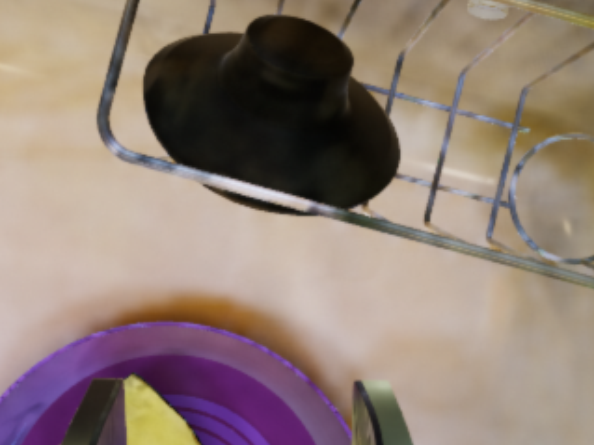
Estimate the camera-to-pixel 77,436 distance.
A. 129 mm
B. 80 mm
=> A.
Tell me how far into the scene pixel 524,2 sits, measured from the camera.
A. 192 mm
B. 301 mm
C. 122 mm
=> A.
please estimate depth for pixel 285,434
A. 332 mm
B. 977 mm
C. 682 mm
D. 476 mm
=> A.
